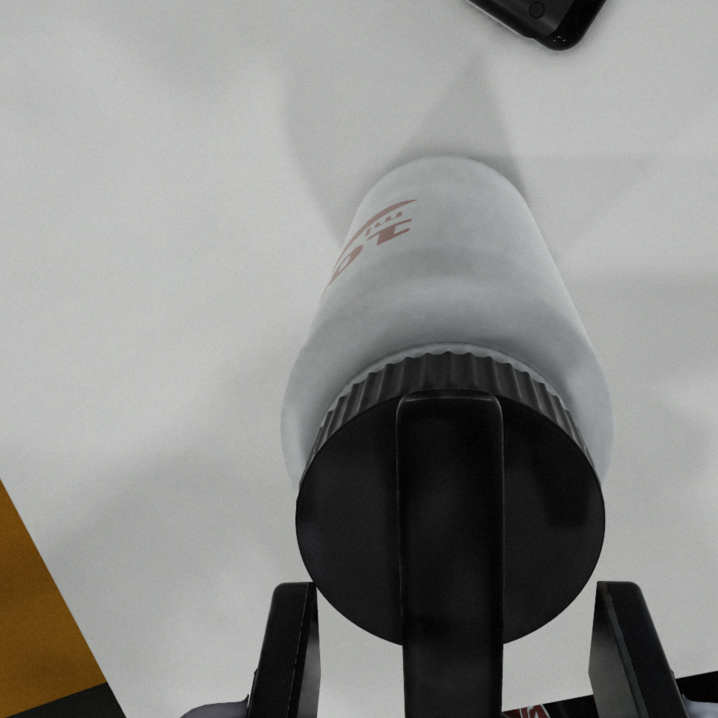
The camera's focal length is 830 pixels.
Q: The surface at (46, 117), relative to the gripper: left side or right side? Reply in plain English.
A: Left!
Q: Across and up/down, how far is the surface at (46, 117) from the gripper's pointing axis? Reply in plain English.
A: It's 17.7 centimeters to the left and 6.2 centimeters up in the gripper's frame.
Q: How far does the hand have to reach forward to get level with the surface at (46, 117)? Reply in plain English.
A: 27.2 centimeters ahead.
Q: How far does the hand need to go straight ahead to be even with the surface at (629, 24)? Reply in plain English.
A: Around 26.5 centimeters to go.
